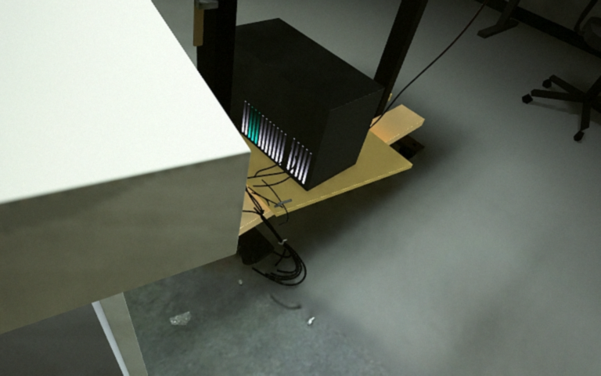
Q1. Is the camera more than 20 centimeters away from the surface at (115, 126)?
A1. No

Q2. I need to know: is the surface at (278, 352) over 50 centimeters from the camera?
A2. Yes

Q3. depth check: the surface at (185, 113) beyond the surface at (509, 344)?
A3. No

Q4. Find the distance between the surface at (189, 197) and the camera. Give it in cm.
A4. 12.8 centimeters

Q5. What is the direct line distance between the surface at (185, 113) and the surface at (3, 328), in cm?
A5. 9.5 centimeters

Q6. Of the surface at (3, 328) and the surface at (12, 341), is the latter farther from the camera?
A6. Yes

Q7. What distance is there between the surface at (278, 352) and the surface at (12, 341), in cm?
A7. 83.1 centimeters

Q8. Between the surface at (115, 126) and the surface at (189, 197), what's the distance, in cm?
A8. 3.3 centimeters

